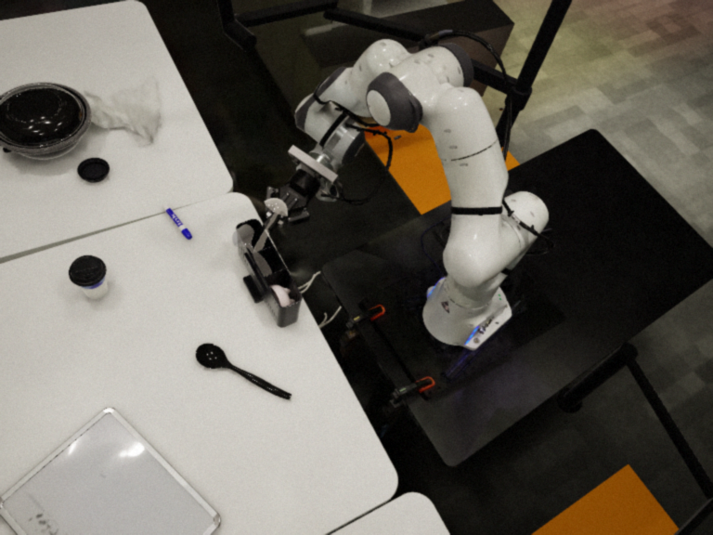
The crumpled translucent sheet seen at [143, 121] vs the black spoon seen at [208, 358]: how much deeper into the scene is the first (m)? Return JSON.

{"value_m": 0.36}

Report the depth value at the black container seen at [257, 293]. Give it in m. Return JSON.

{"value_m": 1.54}

the translucent spoon seen at [278, 206] further than 4 m from cam
Return JSON.

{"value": false}

Need depth of the translucent utensil seen at [239, 241] from the camera. Give it in m. Return JSON.

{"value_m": 1.47}

